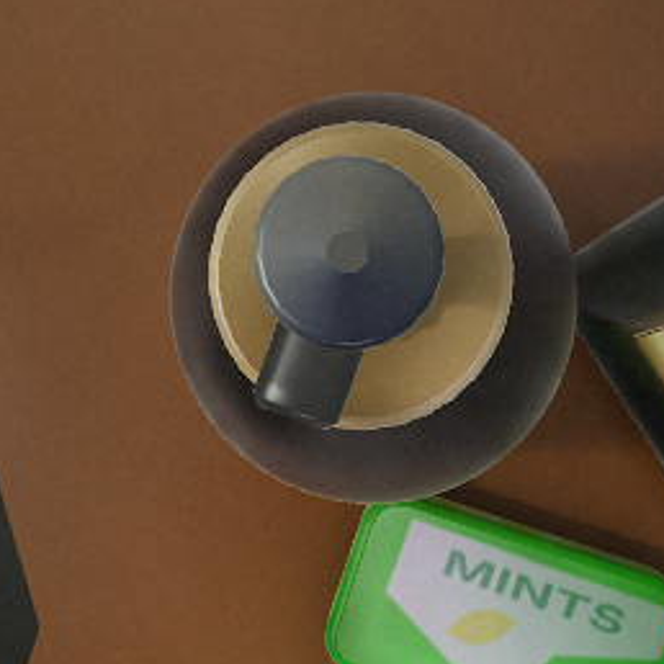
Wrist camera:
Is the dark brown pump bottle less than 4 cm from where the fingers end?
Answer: yes
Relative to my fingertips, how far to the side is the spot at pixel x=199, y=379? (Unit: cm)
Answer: 3.0 cm left
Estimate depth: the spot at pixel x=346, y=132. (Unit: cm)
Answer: about 14.5 cm
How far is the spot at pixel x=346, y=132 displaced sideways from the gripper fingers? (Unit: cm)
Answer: 0.3 cm left
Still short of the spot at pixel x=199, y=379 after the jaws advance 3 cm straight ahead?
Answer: yes
